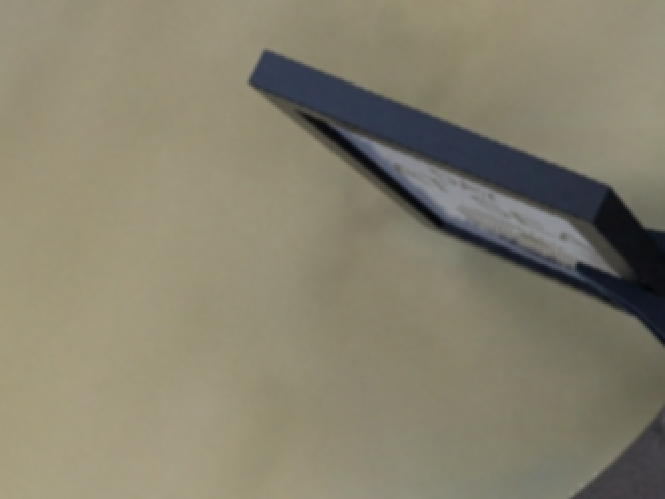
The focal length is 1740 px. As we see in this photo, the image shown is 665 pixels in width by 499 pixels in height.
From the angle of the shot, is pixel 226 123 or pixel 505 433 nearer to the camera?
pixel 505 433

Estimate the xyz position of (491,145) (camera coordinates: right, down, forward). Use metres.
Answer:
(0.058, -0.038, 0.633)

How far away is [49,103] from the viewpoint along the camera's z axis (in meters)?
0.92

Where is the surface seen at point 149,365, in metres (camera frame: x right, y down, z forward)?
(-0.092, 0.058, 0.879)

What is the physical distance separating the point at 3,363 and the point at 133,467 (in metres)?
0.09

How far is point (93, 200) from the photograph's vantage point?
2.968 ft

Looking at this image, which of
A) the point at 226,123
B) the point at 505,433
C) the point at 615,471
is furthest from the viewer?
the point at 615,471

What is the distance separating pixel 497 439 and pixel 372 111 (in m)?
0.25

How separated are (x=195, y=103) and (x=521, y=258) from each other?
0.664 feet

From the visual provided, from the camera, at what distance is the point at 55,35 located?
3.055ft

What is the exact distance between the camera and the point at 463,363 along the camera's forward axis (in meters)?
0.86

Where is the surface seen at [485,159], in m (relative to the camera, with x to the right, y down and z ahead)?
(0.056, -0.033, 0.632)

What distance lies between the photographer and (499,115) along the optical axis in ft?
2.94

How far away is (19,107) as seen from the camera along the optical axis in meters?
0.92

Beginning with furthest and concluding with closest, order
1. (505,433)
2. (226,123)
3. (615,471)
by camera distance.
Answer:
1. (615,471)
2. (226,123)
3. (505,433)

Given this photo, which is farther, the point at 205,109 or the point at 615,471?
the point at 615,471

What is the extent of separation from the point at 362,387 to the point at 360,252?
0.07 meters

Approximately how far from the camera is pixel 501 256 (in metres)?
0.83

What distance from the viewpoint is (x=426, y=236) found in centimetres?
88.2

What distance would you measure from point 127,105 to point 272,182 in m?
0.09

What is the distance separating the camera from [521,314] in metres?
0.87

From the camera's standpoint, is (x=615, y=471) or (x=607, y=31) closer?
(x=607, y=31)

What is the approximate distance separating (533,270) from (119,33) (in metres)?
0.27
